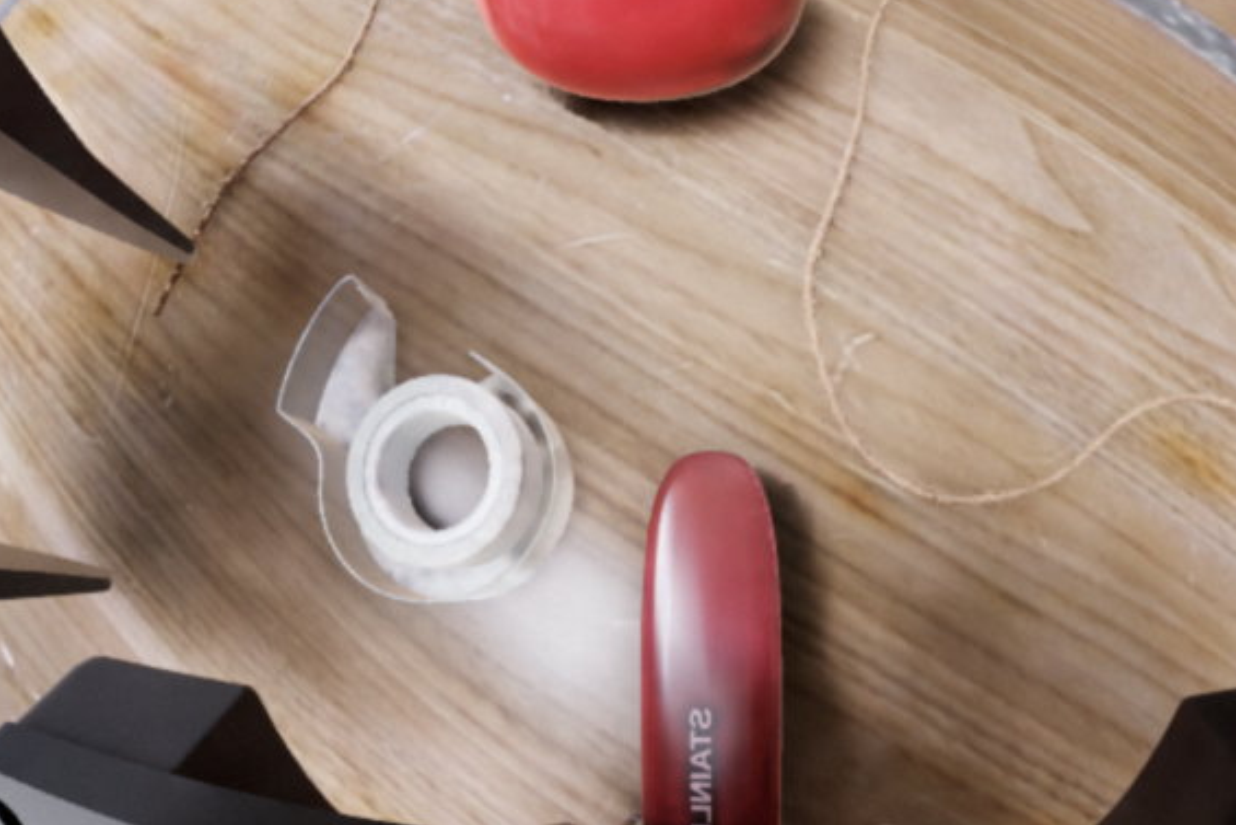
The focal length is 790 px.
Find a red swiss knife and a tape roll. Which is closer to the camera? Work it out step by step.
Red swiss knife: at (698, 753), depth ~ 14.5 cm
Tape roll: at (344, 390), depth ~ 19.4 cm
Depths: 14.5 < 19.4
Answer: red swiss knife
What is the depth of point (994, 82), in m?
0.21
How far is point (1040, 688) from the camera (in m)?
0.17
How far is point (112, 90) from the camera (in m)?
0.23
